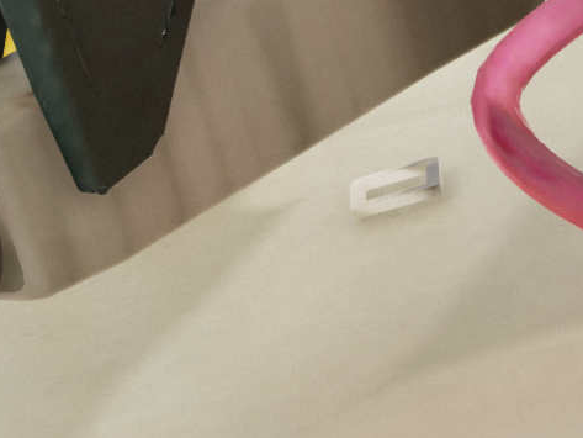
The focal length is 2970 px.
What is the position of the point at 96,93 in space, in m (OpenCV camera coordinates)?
(-0.022, -0.014, 0.339)

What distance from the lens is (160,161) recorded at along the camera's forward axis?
1.163ft

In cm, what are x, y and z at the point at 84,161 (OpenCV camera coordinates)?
(-2.4, -0.7, 34.0)

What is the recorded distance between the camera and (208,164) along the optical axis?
1.182ft

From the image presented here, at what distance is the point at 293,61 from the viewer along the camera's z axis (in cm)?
37.1

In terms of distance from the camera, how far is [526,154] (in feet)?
1.162

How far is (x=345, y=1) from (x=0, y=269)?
0.205 feet

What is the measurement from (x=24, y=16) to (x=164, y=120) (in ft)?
0.082

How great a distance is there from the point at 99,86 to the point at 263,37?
35mm

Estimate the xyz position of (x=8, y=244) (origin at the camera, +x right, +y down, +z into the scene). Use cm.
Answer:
(-3.3, 0.3, 34.2)

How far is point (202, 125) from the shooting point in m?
0.359

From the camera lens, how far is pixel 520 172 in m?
0.354

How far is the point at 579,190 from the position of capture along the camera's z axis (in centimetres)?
35.1

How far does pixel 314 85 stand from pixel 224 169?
0.76 inches

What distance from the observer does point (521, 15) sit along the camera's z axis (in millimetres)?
404

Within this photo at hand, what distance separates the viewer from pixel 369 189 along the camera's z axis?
433 millimetres

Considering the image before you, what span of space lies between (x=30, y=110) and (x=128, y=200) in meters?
0.017

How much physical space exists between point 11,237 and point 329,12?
5.8 cm
